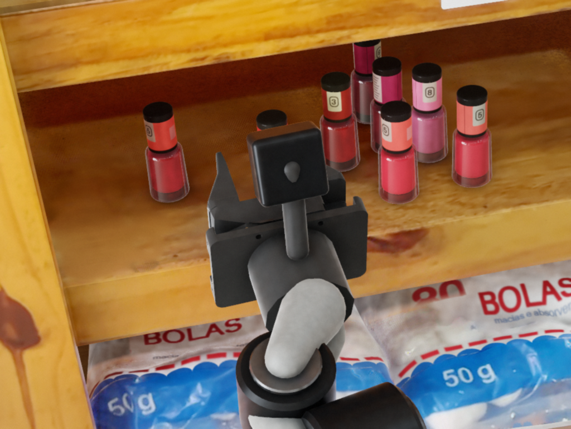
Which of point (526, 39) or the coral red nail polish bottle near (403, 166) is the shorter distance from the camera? The coral red nail polish bottle near (403, 166)
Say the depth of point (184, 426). Around 102.0 cm
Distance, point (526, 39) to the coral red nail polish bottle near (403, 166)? Around 26.9 cm
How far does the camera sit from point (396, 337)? Around 109.5 cm
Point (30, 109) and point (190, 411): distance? Around 30.6 cm
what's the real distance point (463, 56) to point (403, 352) Around 26.5 cm
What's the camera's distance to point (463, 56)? Around 116.3 cm
